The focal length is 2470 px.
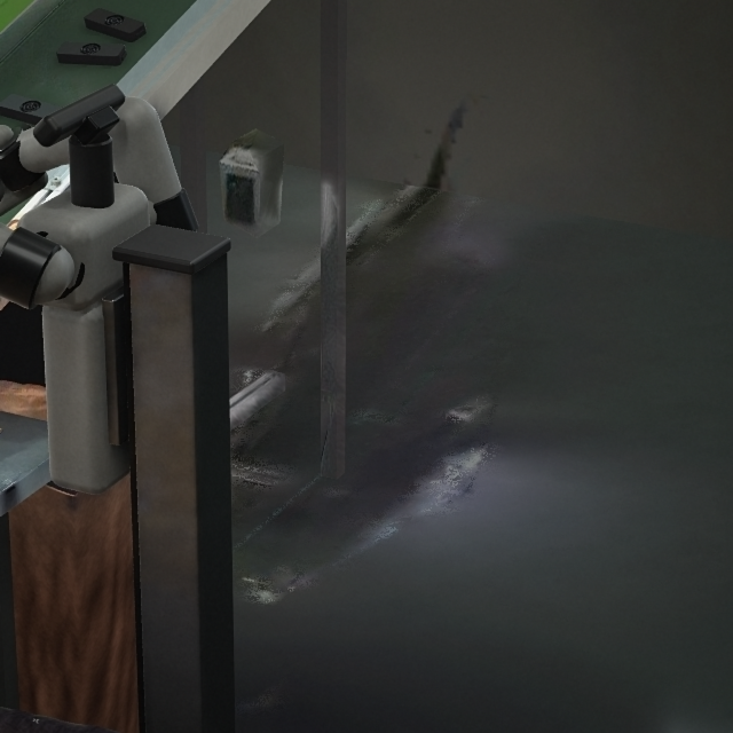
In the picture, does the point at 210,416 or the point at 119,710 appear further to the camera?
the point at 119,710

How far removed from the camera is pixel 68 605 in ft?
13.484

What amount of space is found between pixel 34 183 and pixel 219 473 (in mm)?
550

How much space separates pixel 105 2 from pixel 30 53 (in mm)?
205

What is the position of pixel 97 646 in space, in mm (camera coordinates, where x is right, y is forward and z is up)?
(-454, 4171, -473)

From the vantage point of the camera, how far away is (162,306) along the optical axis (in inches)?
131.30

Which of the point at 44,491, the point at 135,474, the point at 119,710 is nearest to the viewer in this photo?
the point at 135,474

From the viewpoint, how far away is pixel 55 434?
3456mm

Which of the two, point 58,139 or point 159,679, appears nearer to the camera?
point 58,139

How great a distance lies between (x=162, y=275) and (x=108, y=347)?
5.73 inches

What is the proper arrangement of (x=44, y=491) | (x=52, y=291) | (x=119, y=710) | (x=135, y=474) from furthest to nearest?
(x=119, y=710), (x=44, y=491), (x=135, y=474), (x=52, y=291)

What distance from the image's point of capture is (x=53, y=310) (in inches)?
133.11

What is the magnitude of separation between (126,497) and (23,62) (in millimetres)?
906

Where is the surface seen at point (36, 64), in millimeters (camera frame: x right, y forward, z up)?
(-607, 4535, 555)

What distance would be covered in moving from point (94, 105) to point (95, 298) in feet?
0.856

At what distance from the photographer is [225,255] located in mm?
3371

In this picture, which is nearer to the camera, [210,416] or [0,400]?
[210,416]

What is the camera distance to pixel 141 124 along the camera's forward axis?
3454 millimetres

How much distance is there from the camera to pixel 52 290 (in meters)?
3.257

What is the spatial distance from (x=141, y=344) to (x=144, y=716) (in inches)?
23.75

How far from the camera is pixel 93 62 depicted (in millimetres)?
4505

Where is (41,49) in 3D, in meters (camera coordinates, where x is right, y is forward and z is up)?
(-0.602, 4.576, 0.587)

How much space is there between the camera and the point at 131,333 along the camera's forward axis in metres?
3.387
